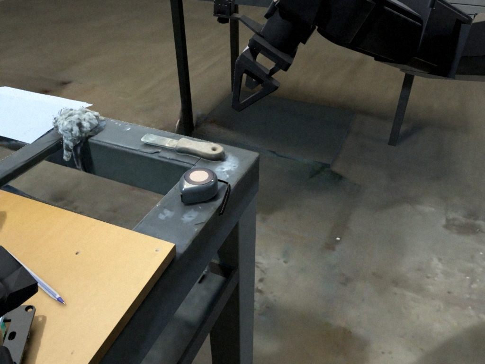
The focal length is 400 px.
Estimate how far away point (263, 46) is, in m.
0.545
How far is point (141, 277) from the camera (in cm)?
53.9
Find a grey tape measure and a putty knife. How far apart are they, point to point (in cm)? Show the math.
Grey tape measure: at (197, 183), depth ≈ 68.0 cm
Putty knife: at (181, 148), depth ≈ 80.6 cm
Offset in the image plane ≈ 8.3 cm
Depth offset = 80.6 - 68.0 = 12.6 cm
Total distance = √(offset in the image plane² + depth offset²) = √(8.3² + 12.6²) = 15.1 cm
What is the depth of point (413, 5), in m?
0.613
